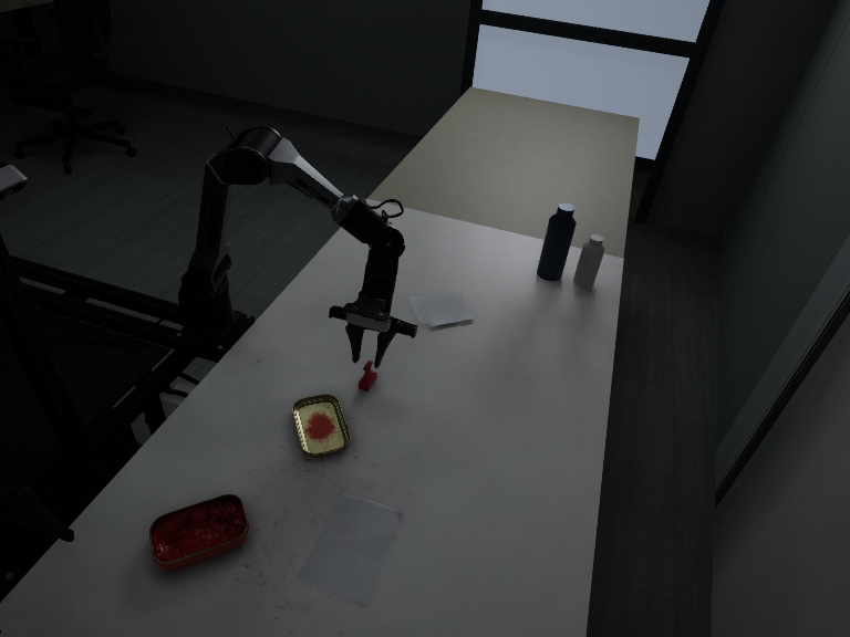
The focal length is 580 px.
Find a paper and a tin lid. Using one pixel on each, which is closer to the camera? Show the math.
Paper: pixel (346, 553), depth ≈ 85.9 cm
Tin lid: pixel (319, 424), depth ≈ 104.3 cm
Comparison: 85.9 < 104.3
Closer: paper
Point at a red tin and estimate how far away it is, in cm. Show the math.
Position in the image: (168, 531)
Opposite edges: (189, 505), (207, 558)
Size in the image = √((207 − 189)² + (558 − 505)²) = 56 px
Real size ≈ 8.5 cm
Distance = focal length × real size ÷ size in the image = 580 × 8.5 ÷ 56 = 88.0 cm
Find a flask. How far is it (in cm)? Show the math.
Position in the image: (556, 247)
Opposite edges: (548, 280), (567, 203)
Size in the image = √((567 − 548)² + (280 − 203)²) = 79 px
Real size ≈ 19.8 cm
Distance = focal length × real size ÷ size in the image = 580 × 19.8 ÷ 79 = 145.4 cm
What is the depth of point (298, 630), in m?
0.77
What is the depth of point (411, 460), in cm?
99.9
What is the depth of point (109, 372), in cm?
113.9
